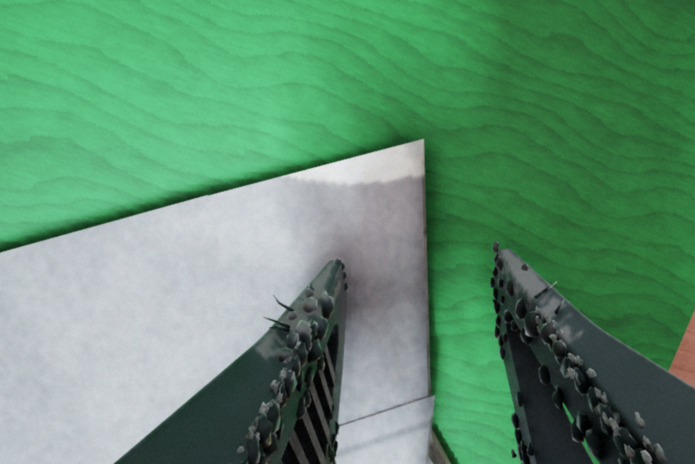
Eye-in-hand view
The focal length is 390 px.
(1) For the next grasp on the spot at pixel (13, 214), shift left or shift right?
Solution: left
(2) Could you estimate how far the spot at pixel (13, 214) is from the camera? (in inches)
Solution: 4.2 in
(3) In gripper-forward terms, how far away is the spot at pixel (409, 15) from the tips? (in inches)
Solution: 2.2 in
